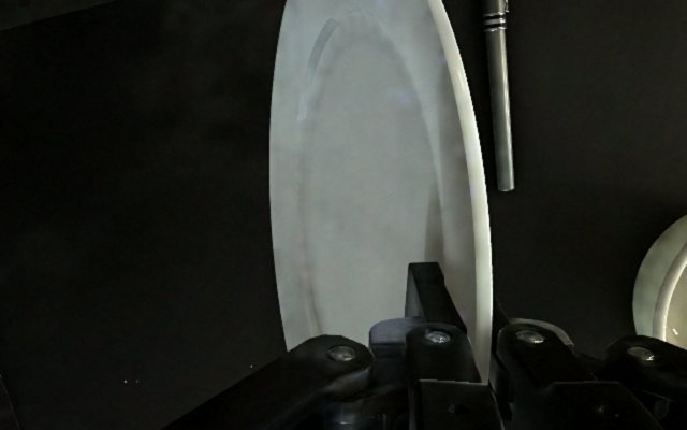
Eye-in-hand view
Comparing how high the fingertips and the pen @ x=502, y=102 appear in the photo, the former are lower.
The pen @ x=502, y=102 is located 21 cm from the end effector's fingertips.
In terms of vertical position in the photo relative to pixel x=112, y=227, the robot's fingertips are further down.
